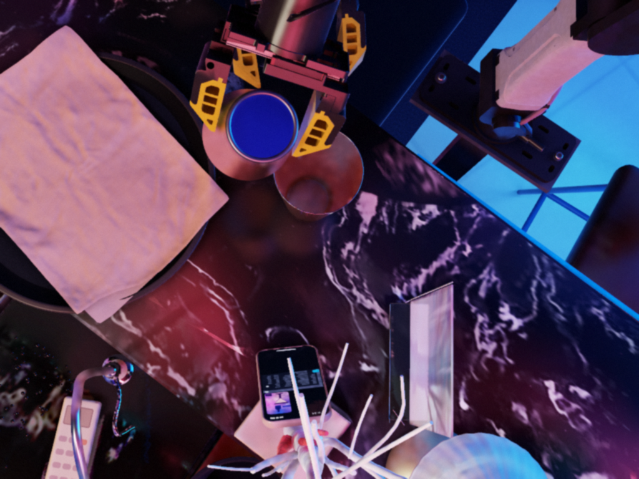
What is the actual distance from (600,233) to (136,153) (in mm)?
794

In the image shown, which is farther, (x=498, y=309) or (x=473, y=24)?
(x=473, y=24)

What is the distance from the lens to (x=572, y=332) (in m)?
1.023

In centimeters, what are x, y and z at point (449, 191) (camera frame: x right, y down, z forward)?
(16.4, -6.0, 103.6)

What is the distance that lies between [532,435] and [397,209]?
0.321 meters

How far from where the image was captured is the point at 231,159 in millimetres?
710

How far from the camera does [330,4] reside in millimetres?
601

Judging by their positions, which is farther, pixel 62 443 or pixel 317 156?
pixel 62 443

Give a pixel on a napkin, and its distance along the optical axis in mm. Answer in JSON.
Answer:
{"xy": [77, 182], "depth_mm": 995}

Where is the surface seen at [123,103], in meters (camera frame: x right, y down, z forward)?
(-0.241, -0.168, 1.012)

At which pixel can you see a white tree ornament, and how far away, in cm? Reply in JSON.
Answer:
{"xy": [299, 463], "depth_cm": 72.9}

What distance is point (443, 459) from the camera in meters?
0.740

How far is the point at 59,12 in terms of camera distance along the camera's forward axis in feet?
3.381

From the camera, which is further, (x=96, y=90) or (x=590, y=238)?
(x=590, y=238)

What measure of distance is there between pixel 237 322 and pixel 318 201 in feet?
0.586

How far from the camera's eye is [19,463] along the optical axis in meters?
1.037

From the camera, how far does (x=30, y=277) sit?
979mm

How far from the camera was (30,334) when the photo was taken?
3.476 ft

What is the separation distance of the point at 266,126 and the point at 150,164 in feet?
1.229

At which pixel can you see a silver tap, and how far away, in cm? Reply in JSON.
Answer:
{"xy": [117, 373], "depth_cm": 100.9}
